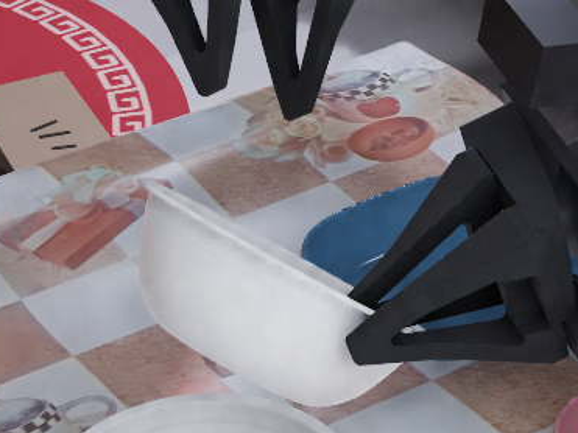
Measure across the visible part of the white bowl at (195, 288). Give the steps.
Actual span ≈ 10.5 cm
Edge pixels: (140, 245), (383, 378)
Span in the image = √((383 - 140)² + (378 - 245)²) = 277 px
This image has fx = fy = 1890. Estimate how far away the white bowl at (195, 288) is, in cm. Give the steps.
Depth = focal length × actual span / span in the image = 1890 × 10.5 / 277 = 71.6 cm
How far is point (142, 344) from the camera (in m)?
0.98
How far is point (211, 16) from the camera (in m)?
0.69
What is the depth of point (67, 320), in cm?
100.0
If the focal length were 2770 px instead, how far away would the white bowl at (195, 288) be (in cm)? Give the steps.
Depth = focal length × actual span / span in the image = 2770 × 10.5 / 277 = 105.0 cm
